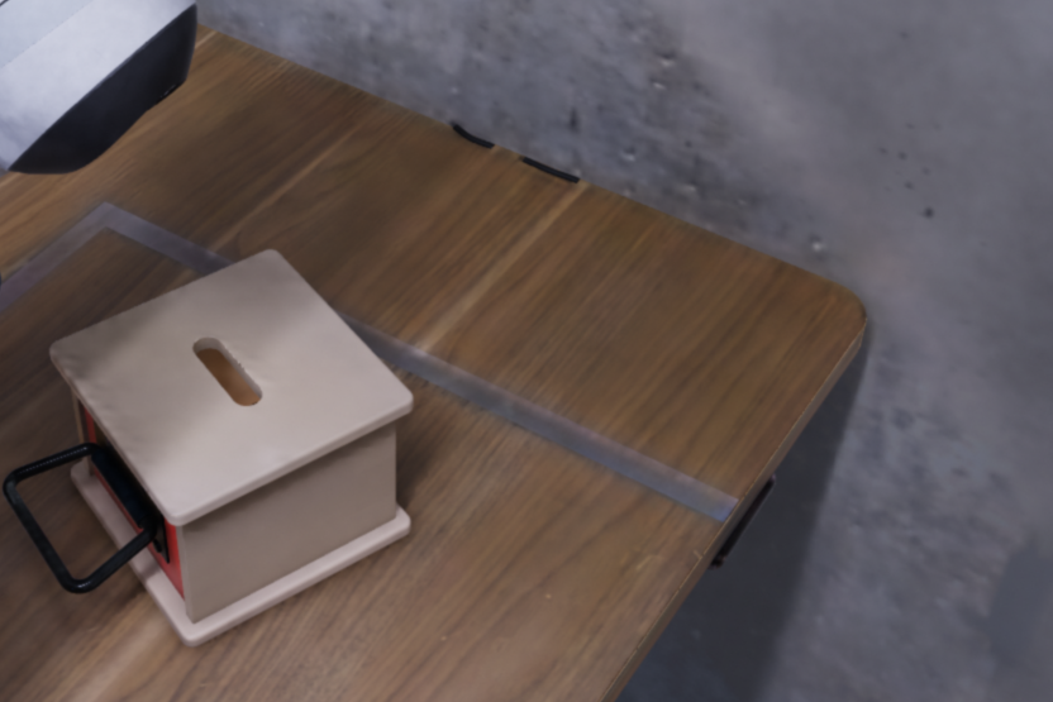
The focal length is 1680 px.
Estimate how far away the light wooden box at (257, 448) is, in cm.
95.1
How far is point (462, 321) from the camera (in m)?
1.106
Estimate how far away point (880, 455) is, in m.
1.183
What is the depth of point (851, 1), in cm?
101.6
